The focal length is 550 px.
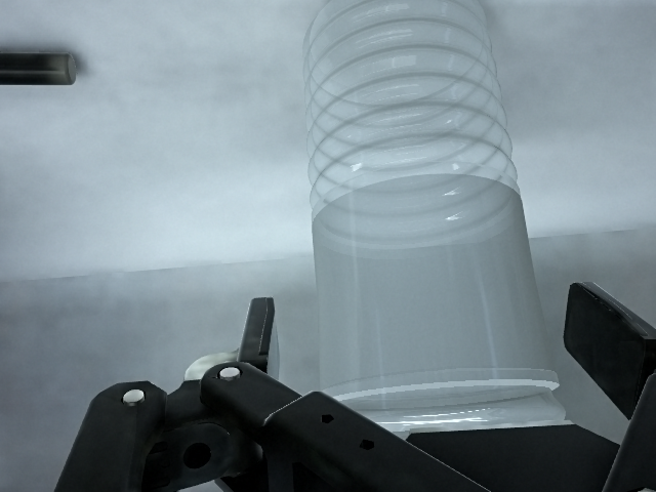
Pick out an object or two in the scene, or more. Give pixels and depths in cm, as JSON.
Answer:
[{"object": "black marker", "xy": [48, 69], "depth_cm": 19.8}]

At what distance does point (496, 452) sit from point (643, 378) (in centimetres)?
5.5

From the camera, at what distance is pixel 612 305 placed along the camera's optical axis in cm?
13.9

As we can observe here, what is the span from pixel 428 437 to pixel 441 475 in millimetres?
20

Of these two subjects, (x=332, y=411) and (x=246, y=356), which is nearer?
(x=332, y=411)

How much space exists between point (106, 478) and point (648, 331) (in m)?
0.12

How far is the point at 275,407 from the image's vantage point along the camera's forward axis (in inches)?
4.02

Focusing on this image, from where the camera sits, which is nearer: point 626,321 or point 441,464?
point 441,464

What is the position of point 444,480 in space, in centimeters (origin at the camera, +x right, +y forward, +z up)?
(1.6, 7.8, -3.3)

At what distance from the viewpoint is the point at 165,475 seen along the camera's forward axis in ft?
0.36

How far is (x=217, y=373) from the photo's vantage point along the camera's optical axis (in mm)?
114

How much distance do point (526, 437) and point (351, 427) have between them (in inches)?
1.28

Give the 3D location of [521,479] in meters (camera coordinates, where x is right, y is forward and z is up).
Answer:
(0.030, 0.087, -0.037)

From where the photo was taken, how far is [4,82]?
200mm

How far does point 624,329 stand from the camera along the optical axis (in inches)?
5.22

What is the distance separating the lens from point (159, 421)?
103mm

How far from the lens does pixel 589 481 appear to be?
8.6 cm

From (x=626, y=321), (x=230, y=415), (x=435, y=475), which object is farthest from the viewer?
(x=626, y=321)
